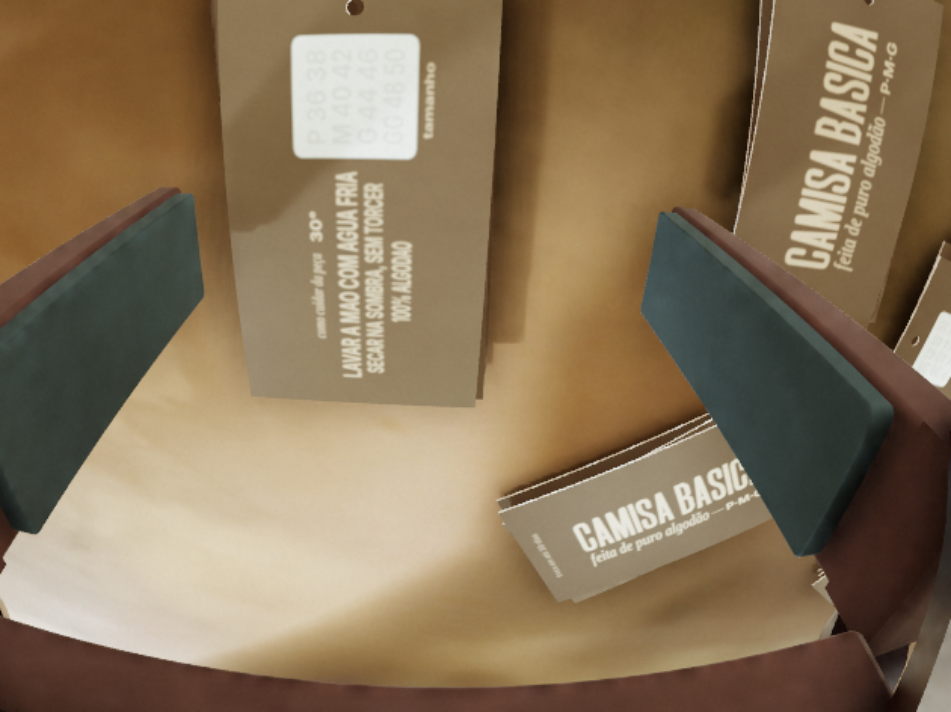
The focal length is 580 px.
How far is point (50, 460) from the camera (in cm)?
5.1
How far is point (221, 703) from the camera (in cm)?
1.9
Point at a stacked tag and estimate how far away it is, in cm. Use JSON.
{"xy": [353, 308], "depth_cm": 11.5}
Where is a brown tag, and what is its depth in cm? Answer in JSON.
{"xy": [580, 549], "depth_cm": 15.9}
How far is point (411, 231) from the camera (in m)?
0.11
